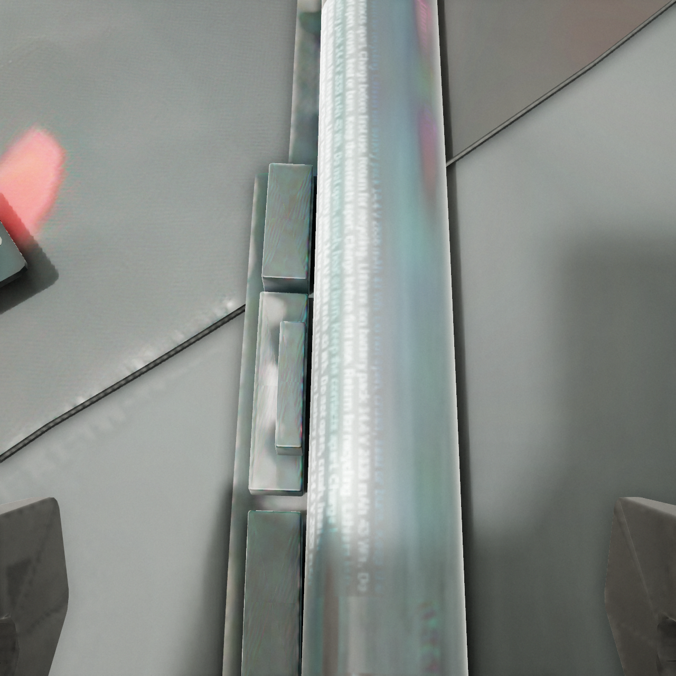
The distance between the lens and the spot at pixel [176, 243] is 16 centimeters.
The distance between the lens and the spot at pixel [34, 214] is 16 centimeters.
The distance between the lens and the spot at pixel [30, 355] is 15 centimeters.
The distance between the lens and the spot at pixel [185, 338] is 15 centimeters.
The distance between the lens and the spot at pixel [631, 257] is 16 centimeters.
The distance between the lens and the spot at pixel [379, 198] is 14 centimeters.
